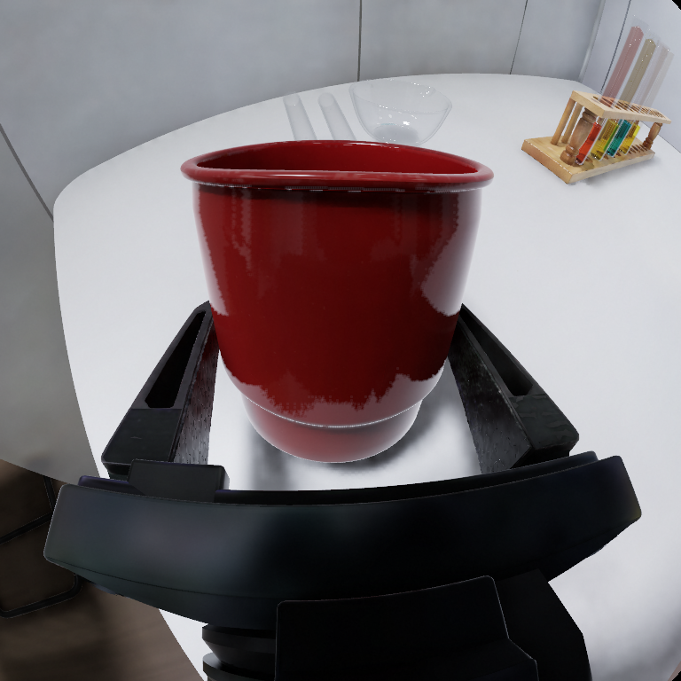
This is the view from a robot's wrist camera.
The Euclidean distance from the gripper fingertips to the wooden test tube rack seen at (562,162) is 30.5 cm.
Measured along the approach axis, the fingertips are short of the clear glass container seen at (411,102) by 24.4 cm.
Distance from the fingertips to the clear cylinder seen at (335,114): 22.4 cm.
